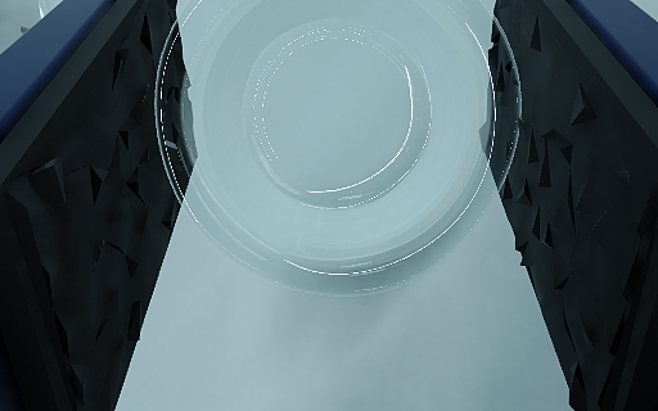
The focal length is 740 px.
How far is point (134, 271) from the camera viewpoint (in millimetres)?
64

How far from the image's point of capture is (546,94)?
6.3 cm

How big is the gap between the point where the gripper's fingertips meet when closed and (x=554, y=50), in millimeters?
34

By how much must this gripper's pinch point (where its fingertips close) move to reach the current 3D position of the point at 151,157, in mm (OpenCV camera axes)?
(-18, 13, -17)

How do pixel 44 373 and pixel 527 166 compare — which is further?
pixel 527 166

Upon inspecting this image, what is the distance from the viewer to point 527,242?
0.073 meters

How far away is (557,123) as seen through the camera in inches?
2.38

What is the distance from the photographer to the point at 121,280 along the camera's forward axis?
2.43 inches

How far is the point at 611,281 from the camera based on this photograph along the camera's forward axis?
4.9 centimetres

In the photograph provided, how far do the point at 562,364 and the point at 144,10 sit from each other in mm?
49

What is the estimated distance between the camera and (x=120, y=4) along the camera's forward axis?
0.226 feet

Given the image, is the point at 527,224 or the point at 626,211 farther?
the point at 527,224

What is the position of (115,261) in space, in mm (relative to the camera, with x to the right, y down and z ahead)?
(-17, 5, 61)

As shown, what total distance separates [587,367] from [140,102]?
0.044 m

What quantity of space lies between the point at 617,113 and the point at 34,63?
0.041 meters

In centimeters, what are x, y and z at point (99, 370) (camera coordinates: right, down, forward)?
(-1.7, 1.2, 5.6)

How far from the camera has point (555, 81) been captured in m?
0.061

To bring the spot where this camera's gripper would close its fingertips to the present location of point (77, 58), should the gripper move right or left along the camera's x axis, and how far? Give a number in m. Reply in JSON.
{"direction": "left", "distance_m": 0.020}

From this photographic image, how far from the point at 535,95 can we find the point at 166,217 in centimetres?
3.9

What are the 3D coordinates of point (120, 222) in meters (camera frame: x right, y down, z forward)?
(-0.017, 0.001, 0.060)

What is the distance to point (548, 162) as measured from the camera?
0.065 meters

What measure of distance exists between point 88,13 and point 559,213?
43 millimetres
